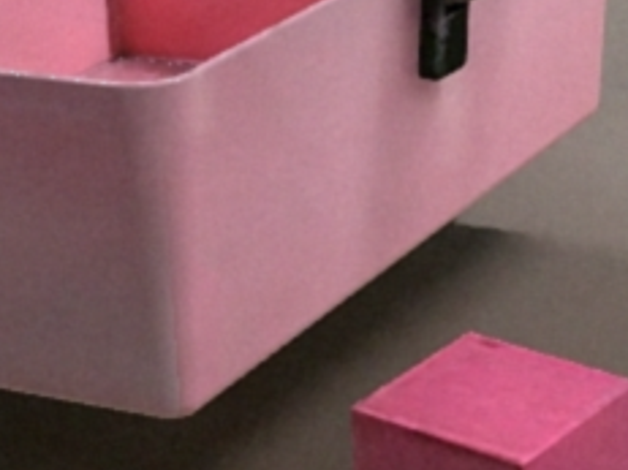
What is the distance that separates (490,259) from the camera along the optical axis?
36.25 inches

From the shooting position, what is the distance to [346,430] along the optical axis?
2.623ft

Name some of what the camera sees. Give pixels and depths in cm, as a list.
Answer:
- pink cube (534, 444): 66.0 cm

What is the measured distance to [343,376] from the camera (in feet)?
2.743

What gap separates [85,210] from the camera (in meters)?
0.655

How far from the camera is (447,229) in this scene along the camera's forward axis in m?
0.949

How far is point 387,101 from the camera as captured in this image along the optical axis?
2.448 feet

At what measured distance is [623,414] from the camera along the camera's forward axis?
27.12 inches

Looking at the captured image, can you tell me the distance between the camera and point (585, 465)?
67.8 centimetres
